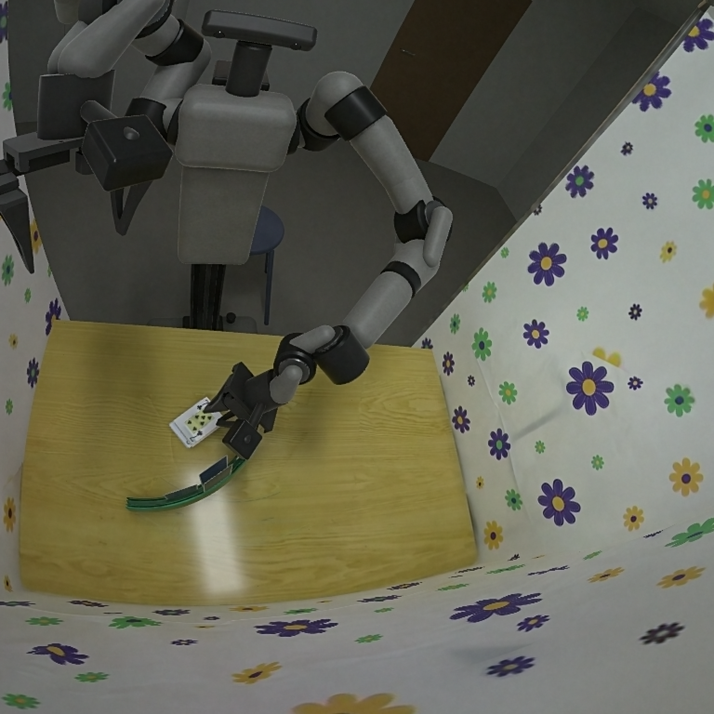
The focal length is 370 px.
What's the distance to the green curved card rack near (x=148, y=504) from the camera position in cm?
about 55.5 cm
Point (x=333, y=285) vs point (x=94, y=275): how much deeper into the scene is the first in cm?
about 54.7 cm
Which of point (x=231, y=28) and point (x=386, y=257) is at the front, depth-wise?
point (x=231, y=28)
